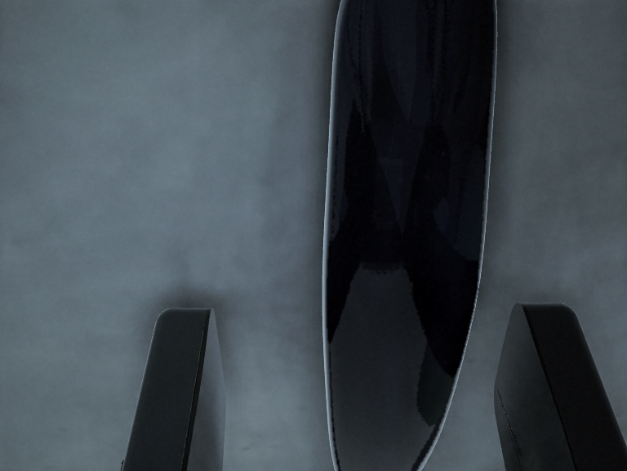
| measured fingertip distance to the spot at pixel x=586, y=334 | 4 cm |
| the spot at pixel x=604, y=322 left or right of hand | right |
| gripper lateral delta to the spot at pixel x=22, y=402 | 5 cm to the left |
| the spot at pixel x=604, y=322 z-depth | 11 cm |
